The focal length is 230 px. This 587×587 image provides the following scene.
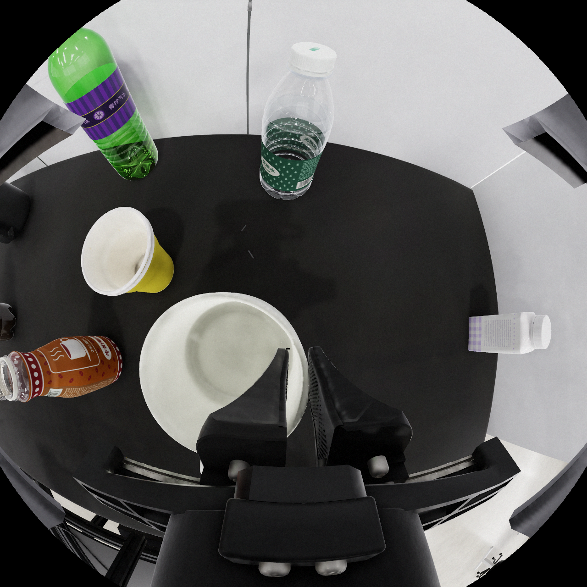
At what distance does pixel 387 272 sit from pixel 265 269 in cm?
14.6

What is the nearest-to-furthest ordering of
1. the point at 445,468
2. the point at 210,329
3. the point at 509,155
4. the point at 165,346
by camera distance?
the point at 445,468, the point at 165,346, the point at 210,329, the point at 509,155

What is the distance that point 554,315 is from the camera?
18.2cm

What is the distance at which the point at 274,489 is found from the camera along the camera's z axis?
0.082 ft

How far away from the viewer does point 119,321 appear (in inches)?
8.56

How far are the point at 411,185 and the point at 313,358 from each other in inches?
12.51

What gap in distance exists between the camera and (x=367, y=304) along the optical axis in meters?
0.26

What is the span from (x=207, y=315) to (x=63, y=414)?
29.9 cm

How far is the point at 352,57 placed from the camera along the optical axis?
14.3 cm

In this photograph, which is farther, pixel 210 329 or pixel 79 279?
pixel 79 279

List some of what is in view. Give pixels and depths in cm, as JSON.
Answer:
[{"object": "yellow cup", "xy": [126, 245], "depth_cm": 19.3}, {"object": "clear water bottle", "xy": [296, 106], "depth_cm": 12.8}, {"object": "white container", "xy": [492, 339], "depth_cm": 23.2}, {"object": "green soda bottle", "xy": [125, 141], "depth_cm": 16.8}, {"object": "brown coffee bottle", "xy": [77, 368], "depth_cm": 13.0}]

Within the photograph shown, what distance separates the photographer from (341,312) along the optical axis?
10.03 inches

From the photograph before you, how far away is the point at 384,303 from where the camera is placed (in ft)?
0.86

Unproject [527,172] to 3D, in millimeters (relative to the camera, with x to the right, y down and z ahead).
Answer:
(359, -186, 194)

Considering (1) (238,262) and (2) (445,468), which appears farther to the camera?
(1) (238,262)

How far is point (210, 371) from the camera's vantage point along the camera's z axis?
0.572 ft

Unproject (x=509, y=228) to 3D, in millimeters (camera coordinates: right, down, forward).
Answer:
(353, -106, 257)

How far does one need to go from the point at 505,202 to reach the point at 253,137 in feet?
1.35
